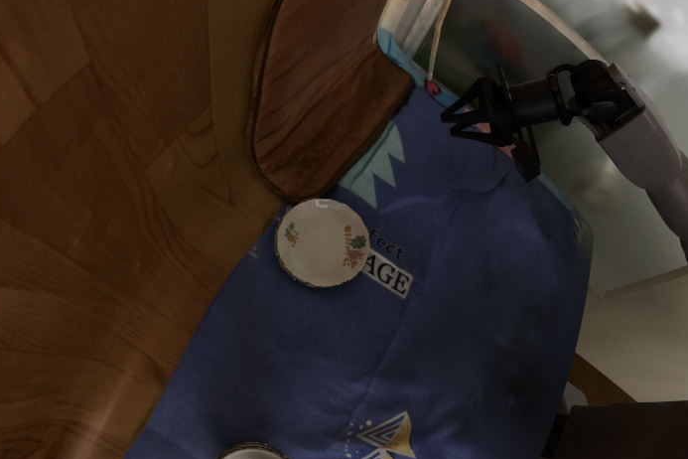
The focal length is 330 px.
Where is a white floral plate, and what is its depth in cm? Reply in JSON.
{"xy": [332, 241], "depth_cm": 41.8}
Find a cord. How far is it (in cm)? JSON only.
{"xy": [443, 15], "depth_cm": 33.4}
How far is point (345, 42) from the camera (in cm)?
40.4
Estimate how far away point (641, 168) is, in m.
0.295
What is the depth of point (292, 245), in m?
0.406
